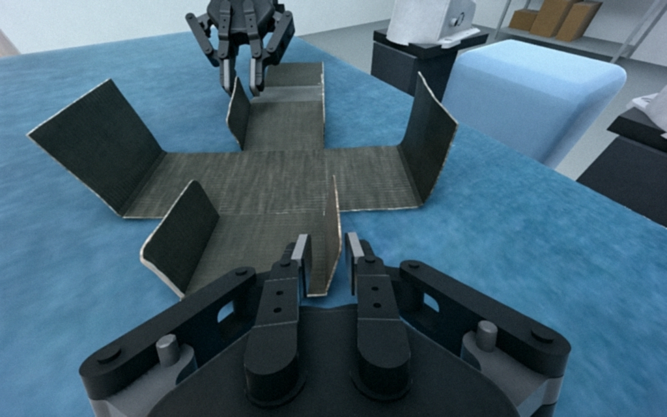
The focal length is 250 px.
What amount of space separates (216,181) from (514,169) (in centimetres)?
32.2

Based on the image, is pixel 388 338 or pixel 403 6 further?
pixel 403 6

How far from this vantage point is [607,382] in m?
0.143

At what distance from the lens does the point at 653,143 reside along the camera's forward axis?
0.975ft

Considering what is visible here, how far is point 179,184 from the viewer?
0.844 feet

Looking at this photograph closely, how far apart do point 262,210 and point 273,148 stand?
99 millimetres

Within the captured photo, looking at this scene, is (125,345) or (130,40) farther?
(130,40)

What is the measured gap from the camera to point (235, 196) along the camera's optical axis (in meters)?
0.246

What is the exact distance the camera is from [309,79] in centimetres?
43.4

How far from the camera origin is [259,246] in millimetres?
200

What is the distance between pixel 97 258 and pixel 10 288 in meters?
0.056

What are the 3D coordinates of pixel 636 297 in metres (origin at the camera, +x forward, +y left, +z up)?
(0.176, -0.215, -0.063)

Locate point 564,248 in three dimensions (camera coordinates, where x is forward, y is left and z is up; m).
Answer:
(0.204, -0.190, -0.033)

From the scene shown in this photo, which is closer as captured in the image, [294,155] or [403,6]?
[294,155]

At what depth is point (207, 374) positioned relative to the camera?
6.2cm

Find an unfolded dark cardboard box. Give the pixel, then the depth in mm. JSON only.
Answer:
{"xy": [207, 230], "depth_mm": 206}

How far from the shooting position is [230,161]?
28.3 centimetres

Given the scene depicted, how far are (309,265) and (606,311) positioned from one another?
0.206m
